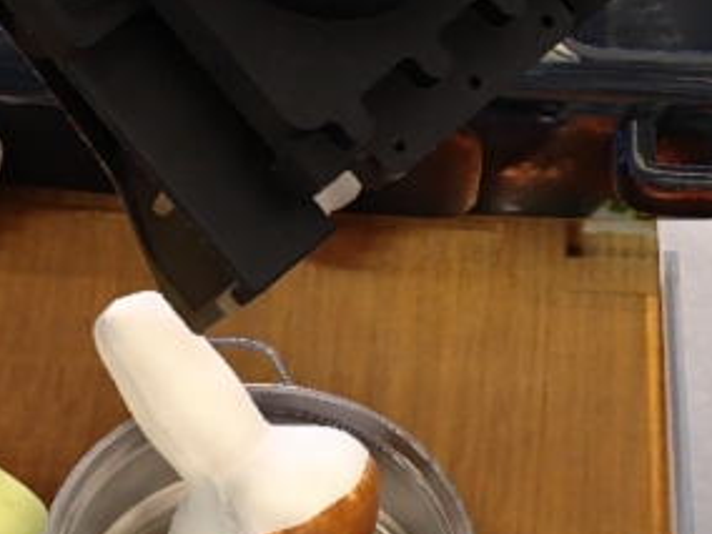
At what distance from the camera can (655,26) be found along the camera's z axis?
0.773 m

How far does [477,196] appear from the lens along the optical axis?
29.07 inches

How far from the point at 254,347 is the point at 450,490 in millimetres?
63

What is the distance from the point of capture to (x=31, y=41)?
503 millimetres

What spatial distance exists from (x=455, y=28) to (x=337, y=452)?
0.550 feet

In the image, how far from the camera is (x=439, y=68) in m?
0.486

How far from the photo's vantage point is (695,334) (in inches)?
62.52

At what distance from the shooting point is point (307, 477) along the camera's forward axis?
63.3 centimetres

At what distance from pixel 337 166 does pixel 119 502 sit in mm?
209

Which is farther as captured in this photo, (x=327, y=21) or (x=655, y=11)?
(x=655, y=11)

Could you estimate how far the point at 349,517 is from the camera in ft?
2.077

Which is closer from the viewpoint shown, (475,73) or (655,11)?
(475,73)

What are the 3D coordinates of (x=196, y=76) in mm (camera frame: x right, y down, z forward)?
(-28, -33, 494)

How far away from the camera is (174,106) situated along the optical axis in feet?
1.610

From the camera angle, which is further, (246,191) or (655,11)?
(655,11)

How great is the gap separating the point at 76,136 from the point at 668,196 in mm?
151

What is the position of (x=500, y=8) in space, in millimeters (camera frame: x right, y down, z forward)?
(25, -45, 494)
